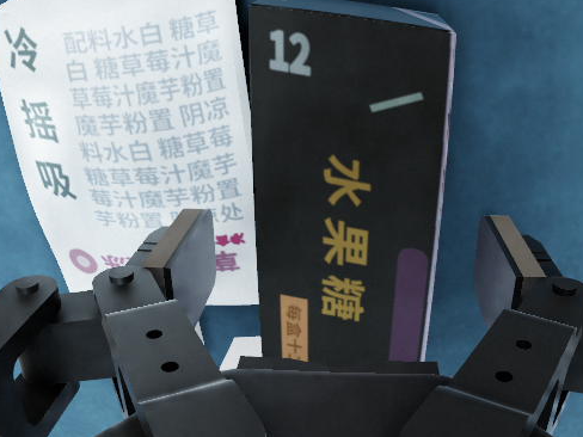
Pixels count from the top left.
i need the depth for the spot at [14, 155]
0.204 m
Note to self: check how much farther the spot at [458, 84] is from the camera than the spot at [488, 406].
0.112 m
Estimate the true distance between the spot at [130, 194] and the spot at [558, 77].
0.138 m
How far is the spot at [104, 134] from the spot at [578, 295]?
0.136 m
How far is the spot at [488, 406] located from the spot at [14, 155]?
0.191 m
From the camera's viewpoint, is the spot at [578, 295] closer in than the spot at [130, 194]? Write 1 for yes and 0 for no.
1
